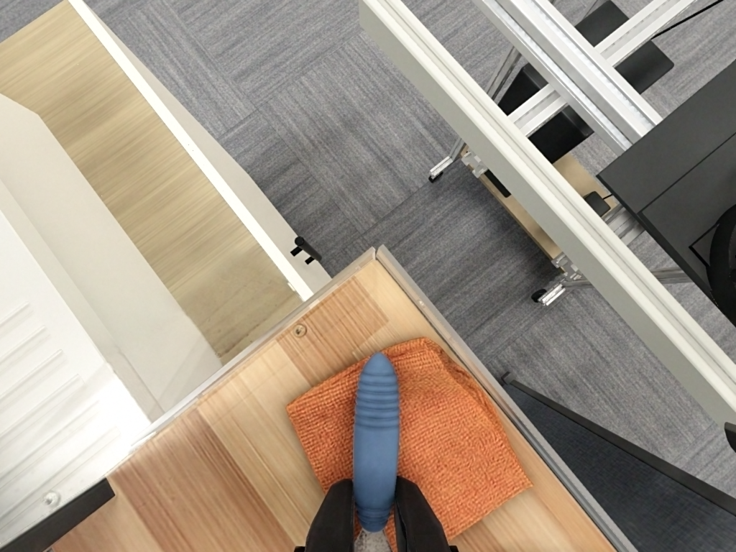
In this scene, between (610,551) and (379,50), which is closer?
(610,551)

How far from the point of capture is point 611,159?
79.8 cm

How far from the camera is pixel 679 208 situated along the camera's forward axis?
16.4 centimetres

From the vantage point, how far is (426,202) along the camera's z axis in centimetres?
78.7

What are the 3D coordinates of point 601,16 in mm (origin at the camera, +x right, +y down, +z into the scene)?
(393, -437, 455)

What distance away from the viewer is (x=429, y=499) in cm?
14.6

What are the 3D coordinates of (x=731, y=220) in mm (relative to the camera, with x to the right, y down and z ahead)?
(210, -32, 156)

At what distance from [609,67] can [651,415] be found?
3.174ft

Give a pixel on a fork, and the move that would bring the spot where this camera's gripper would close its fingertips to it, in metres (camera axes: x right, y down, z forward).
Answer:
(375, 491), offset (0.000, -0.015, -0.014)

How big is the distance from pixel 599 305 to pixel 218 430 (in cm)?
95.0

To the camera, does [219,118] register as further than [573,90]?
Yes

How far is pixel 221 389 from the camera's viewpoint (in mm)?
158

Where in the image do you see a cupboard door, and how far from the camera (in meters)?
(294,255), 0.353 meters

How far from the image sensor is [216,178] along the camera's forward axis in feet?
0.955

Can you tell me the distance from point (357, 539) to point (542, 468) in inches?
4.27

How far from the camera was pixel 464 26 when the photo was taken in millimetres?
839

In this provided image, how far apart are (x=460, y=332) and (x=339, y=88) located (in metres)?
0.808

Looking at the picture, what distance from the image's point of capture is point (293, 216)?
783mm
